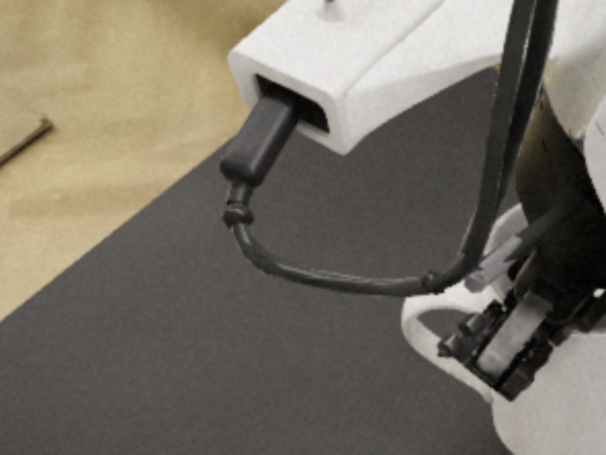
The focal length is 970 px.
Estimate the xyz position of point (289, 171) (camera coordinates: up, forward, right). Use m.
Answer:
(0.041, 0.723, -0.009)

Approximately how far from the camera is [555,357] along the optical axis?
403mm

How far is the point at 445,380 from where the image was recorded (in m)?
0.58

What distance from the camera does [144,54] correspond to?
6.903 ft

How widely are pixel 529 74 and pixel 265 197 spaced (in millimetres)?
525

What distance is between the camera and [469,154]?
70.3 centimetres

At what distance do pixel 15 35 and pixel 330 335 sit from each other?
5.863 ft

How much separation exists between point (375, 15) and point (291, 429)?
37.0cm

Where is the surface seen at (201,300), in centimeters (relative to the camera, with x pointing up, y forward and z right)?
(-4.9, 65.7, -6.7)

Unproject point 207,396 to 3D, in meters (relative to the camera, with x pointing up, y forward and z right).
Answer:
(-0.104, 0.605, -0.058)

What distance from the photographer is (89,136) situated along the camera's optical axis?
1.96 meters

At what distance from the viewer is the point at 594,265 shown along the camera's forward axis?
0.28 meters

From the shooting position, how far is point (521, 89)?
191mm

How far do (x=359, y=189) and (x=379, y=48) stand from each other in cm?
45.5

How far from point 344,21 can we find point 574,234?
0.09 m

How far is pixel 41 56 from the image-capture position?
2.16m

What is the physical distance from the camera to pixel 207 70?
203.4 centimetres

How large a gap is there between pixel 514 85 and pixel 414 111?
56.1 centimetres
